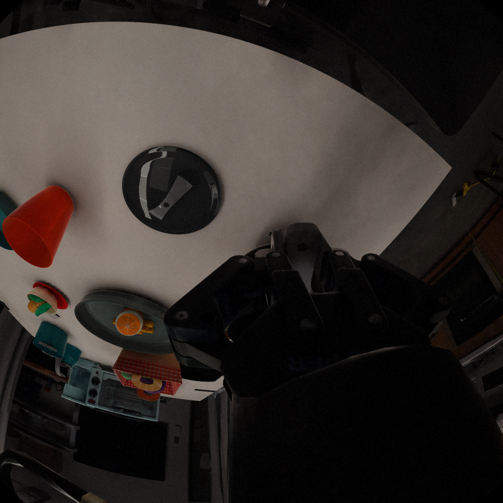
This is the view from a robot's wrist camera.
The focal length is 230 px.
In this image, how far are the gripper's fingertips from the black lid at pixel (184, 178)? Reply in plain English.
Straight-line range from the fingertips to the black lid at pixel (184, 178): 4.8 inches.
